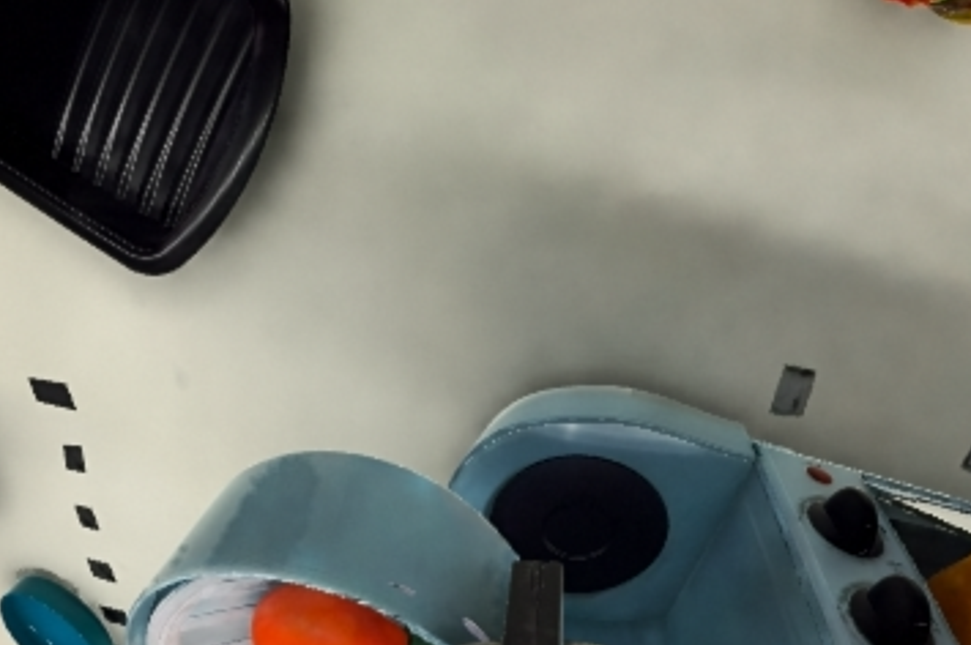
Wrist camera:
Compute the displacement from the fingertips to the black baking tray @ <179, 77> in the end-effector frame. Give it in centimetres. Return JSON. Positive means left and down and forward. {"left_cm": 17.2, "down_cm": -14.9, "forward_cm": 16.1}
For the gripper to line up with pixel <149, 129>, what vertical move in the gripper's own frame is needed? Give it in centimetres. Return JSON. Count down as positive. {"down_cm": -12.6}
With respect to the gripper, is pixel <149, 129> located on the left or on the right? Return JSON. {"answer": "left"}
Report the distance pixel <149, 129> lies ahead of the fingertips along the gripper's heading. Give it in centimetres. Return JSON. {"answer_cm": 16.3}
